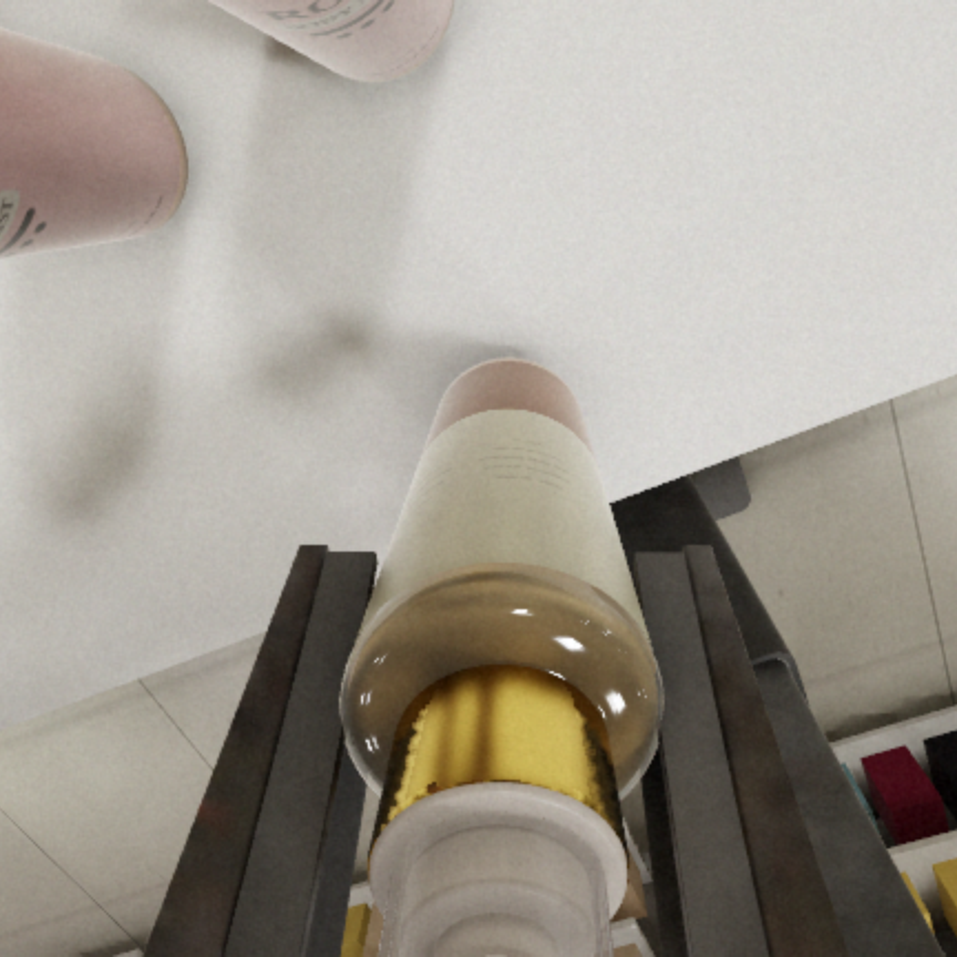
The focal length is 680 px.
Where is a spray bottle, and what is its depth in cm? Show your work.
Location: (506, 652)
Opposite edges: (356, 635), (648, 638)
Apparent span = √((648 − 356)² + (638 − 635)²) = 292 px
True span ≈ 3.6 cm
Distance = focal length × true span ÷ apparent span = 680 × 3.6 ÷ 292 = 8.4 cm
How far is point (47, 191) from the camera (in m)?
0.122
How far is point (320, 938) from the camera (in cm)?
8.1
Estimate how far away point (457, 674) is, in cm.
7.7
